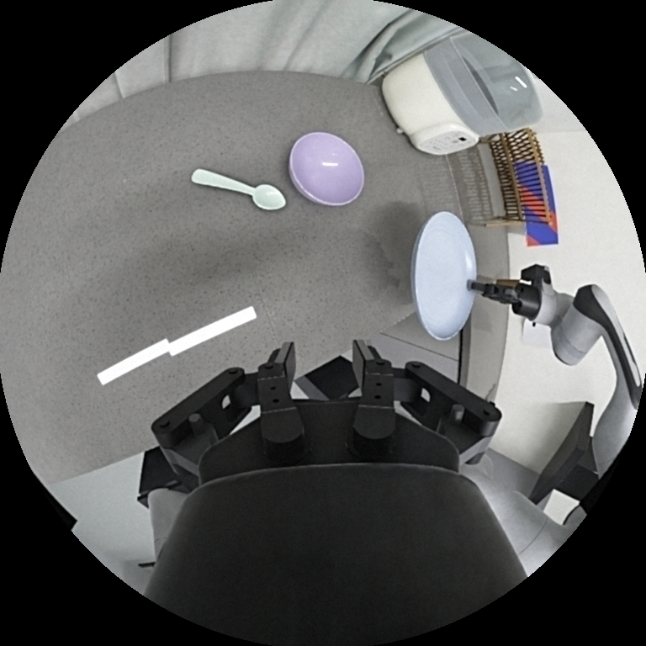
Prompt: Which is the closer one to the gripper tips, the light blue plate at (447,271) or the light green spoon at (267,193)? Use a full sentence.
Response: Of the two candidates, the light blue plate and the light green spoon, the one nearest the TCP is the light green spoon.

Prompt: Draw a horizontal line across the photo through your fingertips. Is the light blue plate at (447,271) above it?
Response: Yes.

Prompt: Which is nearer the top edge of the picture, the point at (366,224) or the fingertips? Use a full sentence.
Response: The point at (366,224) is closer to the top edge than the fingertips.

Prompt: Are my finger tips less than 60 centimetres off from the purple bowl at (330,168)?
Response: Yes

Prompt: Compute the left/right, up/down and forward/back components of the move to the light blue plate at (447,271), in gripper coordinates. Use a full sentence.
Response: The hand-frame displacement from the fingertips to the light blue plate at (447,271) is 24.3 centimetres right, 5.8 centimetres up and 24.6 centimetres forward.

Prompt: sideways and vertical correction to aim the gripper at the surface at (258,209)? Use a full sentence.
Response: In the wrist camera view, aligning the jaws with the surface at (258,209) takes a move of 10.0 centimetres left and 15.3 centimetres up.

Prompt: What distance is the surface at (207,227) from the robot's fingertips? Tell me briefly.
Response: Distance from the fingertips to the surface at (207,227): 27.4 centimetres.

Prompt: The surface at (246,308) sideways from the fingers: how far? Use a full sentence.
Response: The left/right gap between the gripper fingers and the surface at (246,308) measures 11.9 centimetres left.

